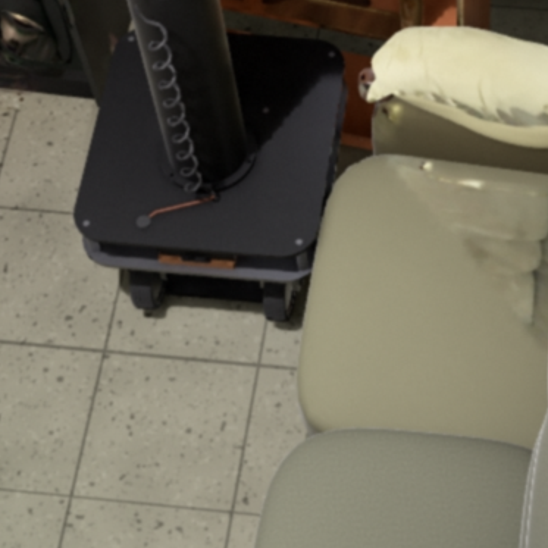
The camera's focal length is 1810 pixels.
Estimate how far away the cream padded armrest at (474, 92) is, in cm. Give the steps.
Physical size: about 19.1 cm
Edge pixels: (466, 127), (490, 31)
Size in the image = sqrt((490 - 466)^2 + (127 - 31)^2) = 99 px
Depth = focal length * physical size / size in the image = 1810 * 19.1 / 99 = 349.2 cm
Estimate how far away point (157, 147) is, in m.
3.636
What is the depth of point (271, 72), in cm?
372.2
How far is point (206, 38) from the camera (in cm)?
320.8
